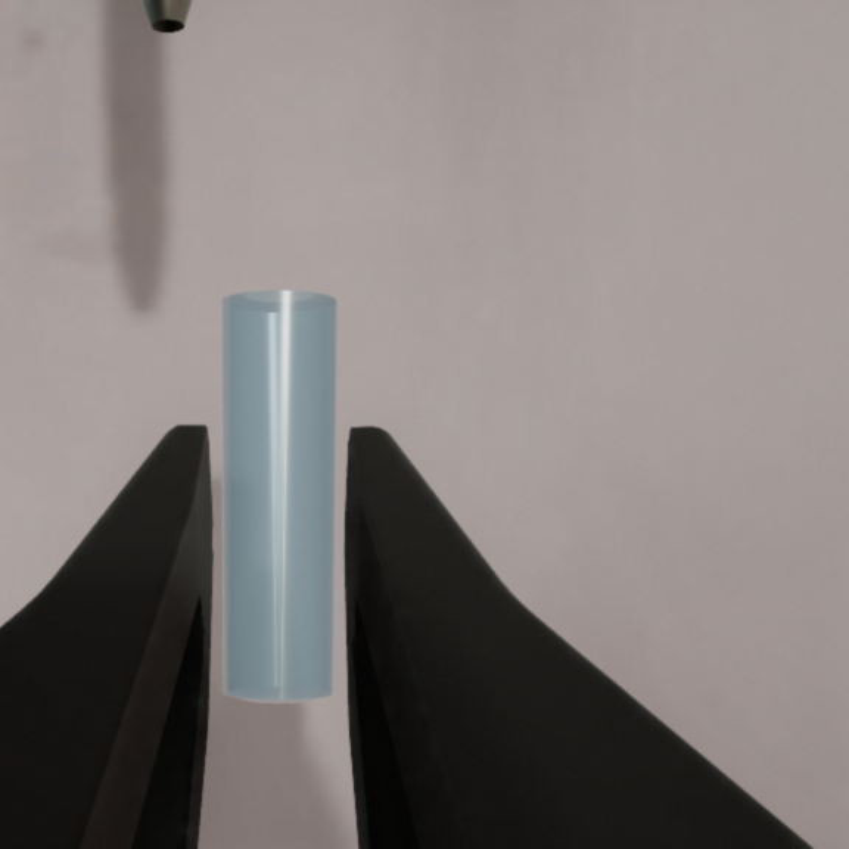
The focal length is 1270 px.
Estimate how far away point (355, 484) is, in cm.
9.7
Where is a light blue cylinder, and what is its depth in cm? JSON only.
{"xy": [267, 437], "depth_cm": 10.3}
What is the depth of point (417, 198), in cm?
18.1
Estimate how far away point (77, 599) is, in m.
0.07
